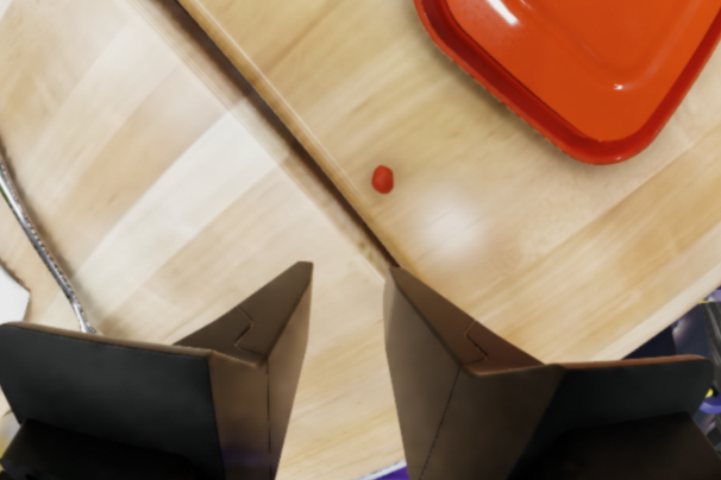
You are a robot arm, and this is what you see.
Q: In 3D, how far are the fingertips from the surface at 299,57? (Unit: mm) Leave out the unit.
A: 79
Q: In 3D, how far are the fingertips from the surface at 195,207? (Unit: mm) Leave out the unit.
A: 80
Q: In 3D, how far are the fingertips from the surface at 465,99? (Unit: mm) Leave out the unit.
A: 80
